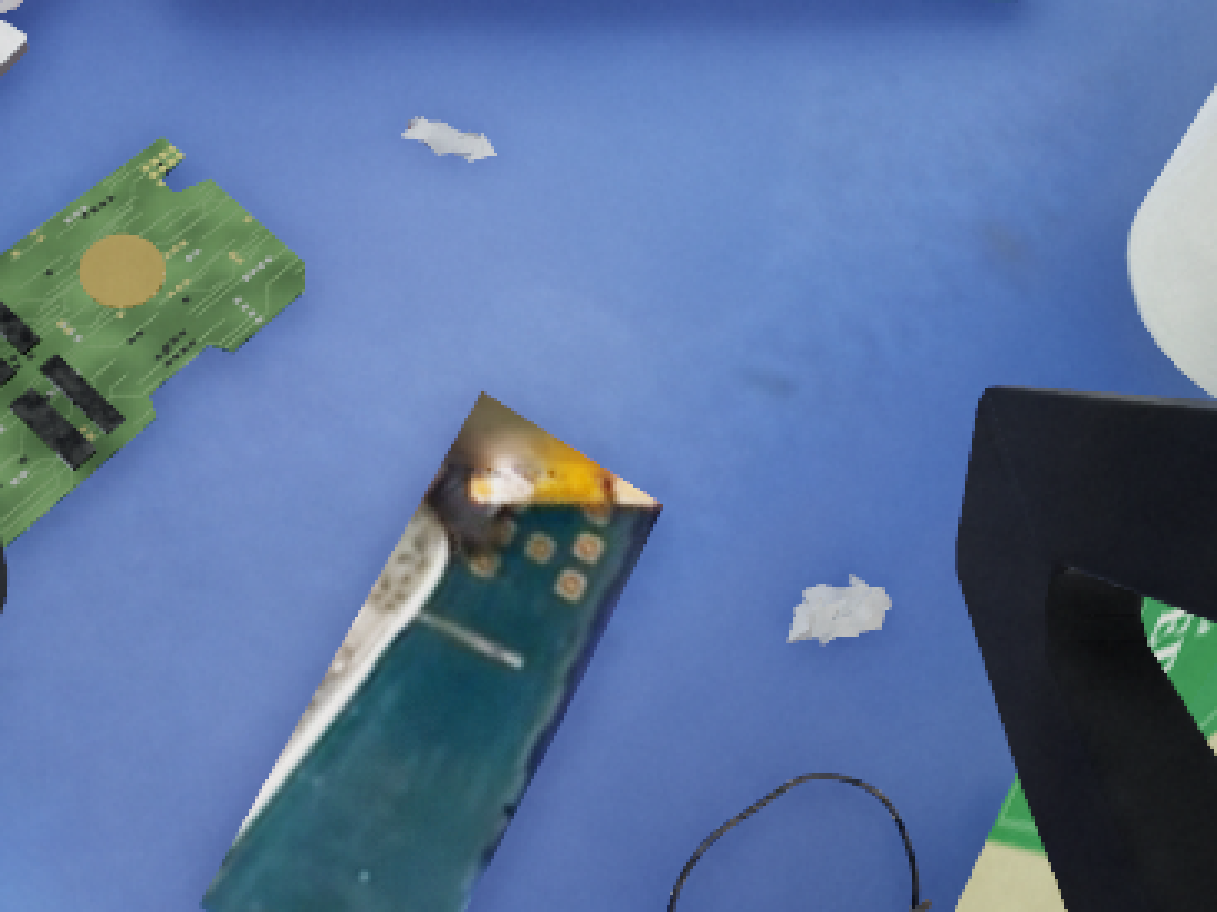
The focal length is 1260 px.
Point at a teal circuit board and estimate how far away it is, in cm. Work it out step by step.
Pixel: (475, 668)
Endpoints: (338, 647), (541, 759)
Apparent size = √((541 − 338)² + (759 − 647)²) = 232 px
True size ≈ 3.8 cm
Distance from the camera = focal length × true size ÷ apparent size = 1260 × 3.8 ÷ 232 = 20.6 cm
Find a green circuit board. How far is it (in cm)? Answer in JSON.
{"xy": [127, 300], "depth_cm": 22.4}
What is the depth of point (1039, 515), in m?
0.07
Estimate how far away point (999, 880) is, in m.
0.20
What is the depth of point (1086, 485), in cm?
6.9
